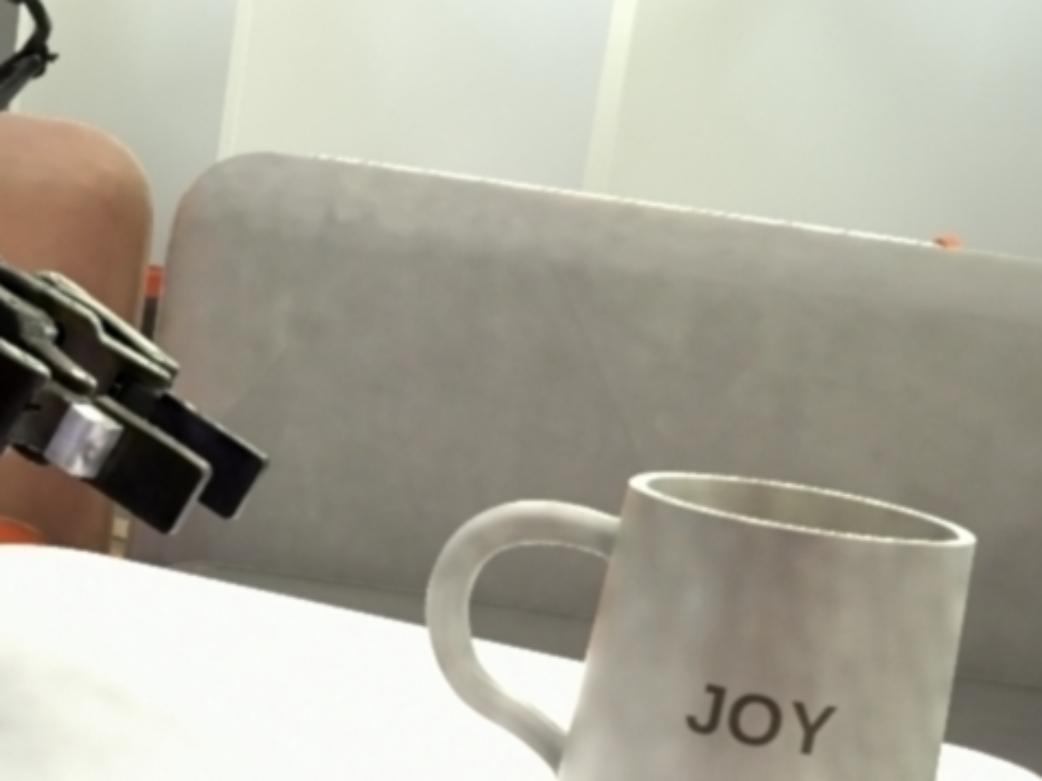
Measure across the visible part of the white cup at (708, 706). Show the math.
Actual span ≈ 13.1 cm
Edges: (435, 662), (941, 745)
Span in pixels = sqrt((941 - 435)^2 + (745 - 662)^2) = 513 px
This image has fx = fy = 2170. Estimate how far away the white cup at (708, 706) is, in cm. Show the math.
Depth = focal length * actual span / span in pixels = 2170 * 13.1 / 513 = 55.4 cm
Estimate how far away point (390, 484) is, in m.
1.825
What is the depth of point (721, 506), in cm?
59.7
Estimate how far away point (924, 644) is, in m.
0.529
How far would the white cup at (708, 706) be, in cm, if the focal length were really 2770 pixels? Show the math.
Depth = focal length * actual span / span in pixels = 2770 * 13.1 / 513 = 70.7 cm
